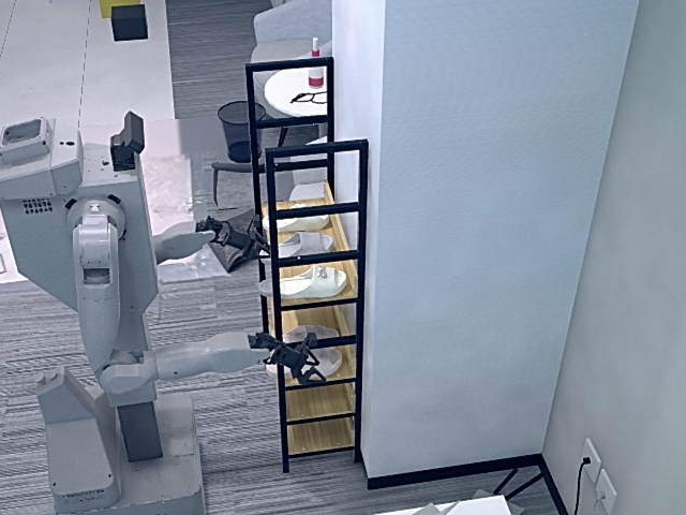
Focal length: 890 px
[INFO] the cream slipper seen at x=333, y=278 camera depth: 2.9 meters
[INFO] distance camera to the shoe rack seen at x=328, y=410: 3.3 meters
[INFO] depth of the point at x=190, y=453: 3.2 meters
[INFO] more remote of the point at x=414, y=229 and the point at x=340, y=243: The point at x=340, y=243
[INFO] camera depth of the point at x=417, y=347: 3.0 meters
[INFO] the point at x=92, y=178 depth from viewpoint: 2.4 meters
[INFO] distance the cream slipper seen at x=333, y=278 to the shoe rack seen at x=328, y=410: 0.6 meters
